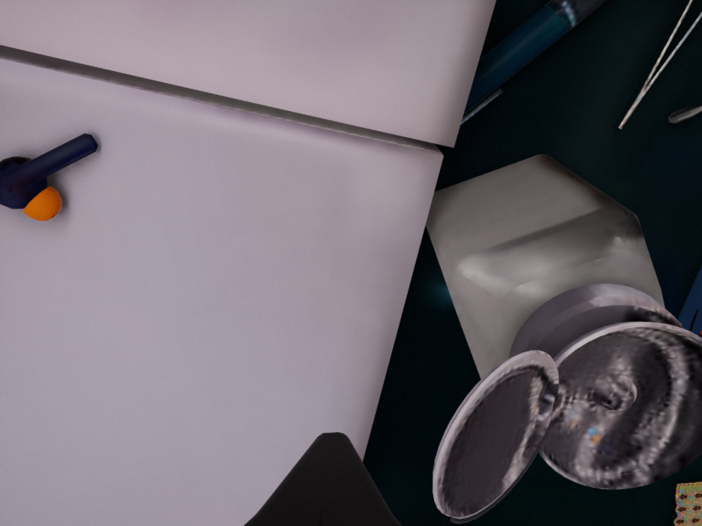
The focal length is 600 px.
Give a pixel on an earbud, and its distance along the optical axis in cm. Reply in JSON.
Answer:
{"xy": [31, 179], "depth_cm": 17.8}

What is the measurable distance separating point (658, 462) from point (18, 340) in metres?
0.203

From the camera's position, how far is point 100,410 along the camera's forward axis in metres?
0.219

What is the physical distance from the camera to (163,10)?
0.172 metres

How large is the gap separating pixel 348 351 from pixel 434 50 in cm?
10.3

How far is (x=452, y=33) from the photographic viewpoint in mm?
175

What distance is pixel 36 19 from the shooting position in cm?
17.3

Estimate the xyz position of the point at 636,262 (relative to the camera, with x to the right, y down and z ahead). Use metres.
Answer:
(0.072, 0.000, 0.150)

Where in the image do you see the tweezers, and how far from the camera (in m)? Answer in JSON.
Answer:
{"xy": [650, 74], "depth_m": 0.223}

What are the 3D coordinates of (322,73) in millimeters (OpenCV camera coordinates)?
(-9, -57, 179)

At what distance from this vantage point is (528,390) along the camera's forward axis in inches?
4.93

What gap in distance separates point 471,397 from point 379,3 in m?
0.119

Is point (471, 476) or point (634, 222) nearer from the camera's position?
point (471, 476)

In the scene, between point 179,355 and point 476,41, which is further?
point 179,355

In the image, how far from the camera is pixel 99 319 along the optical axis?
20.6 centimetres

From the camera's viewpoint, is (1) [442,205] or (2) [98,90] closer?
(2) [98,90]

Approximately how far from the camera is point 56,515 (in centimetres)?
23.6

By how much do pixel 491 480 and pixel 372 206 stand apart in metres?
0.093

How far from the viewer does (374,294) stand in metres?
0.201
